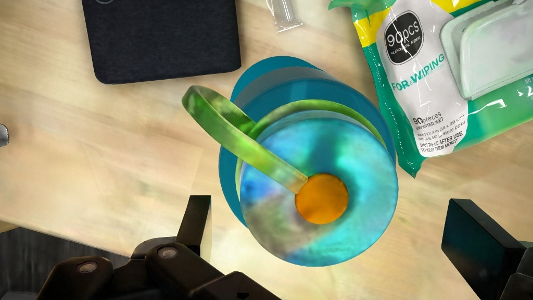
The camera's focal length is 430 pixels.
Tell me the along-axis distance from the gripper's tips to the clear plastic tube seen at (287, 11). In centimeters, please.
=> Along where the gripper points, the separation between its tips and the clear plastic tube seen at (287, 11) is 21.1cm.
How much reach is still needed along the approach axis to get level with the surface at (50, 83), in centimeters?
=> Moving straight along its axis, the tool tip reaches the level of the surface at (50, 83) after 22.1cm.
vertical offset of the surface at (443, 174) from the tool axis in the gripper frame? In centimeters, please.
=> The TCP, moving up or down in gripper coordinates to center on the surface at (443, 174), needs to go 7.1cm down.
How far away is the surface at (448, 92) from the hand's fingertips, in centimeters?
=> The Euclidean distance from the gripper fingertips to the surface at (448, 92) is 20.9cm.
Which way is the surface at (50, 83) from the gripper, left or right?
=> Measured against the claw, the surface at (50, 83) lies left.
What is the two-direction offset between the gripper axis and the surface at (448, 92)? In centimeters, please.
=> Aligning the claw with the surface at (448, 92) in the gripper's own frame takes 12.4cm right and 1.7cm up.
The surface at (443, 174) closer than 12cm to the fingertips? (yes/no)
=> no
